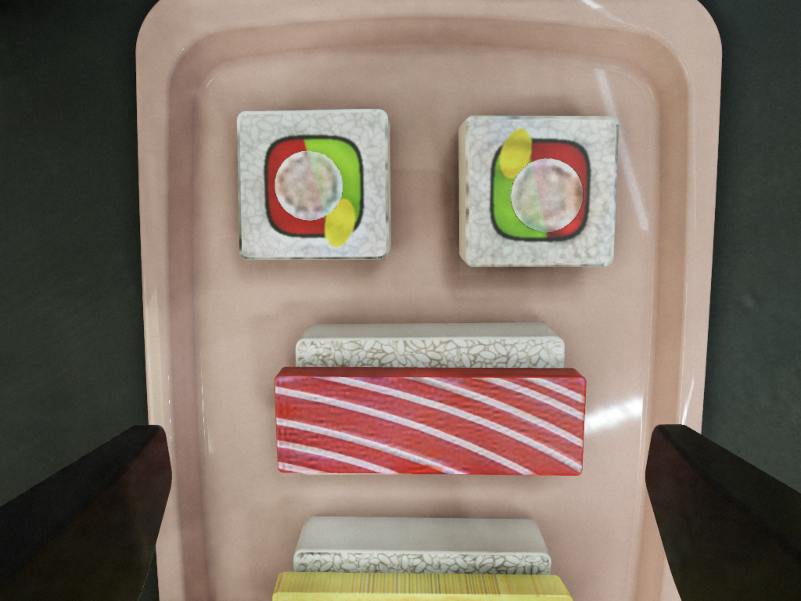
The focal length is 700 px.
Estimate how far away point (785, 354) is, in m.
0.203
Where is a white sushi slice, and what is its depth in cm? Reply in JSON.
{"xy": [304, 196], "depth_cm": 17.3}
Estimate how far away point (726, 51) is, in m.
0.190
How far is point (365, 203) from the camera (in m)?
0.173
